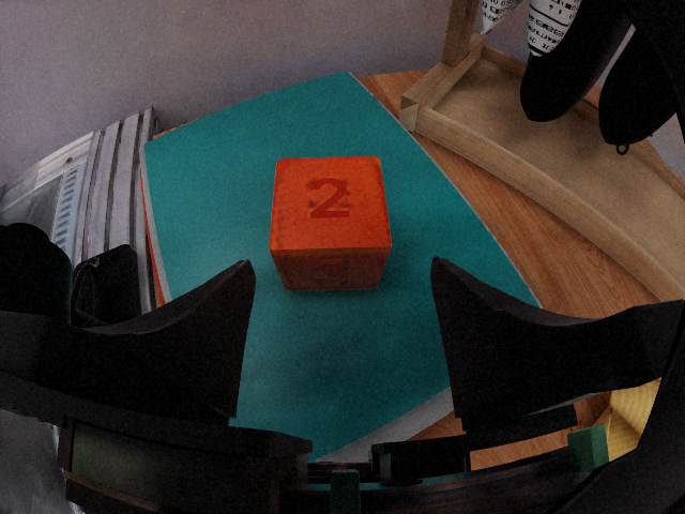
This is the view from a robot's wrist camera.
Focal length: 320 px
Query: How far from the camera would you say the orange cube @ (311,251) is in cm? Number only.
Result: 16
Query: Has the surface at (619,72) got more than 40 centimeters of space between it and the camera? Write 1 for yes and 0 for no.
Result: 0
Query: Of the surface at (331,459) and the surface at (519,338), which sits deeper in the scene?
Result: surface at (331,459)
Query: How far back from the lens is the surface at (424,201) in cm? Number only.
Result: 24
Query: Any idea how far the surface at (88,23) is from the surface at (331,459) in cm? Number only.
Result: 45
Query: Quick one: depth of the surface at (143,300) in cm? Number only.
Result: 22
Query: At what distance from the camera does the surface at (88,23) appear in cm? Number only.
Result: 20
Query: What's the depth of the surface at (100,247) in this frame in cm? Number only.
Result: 24
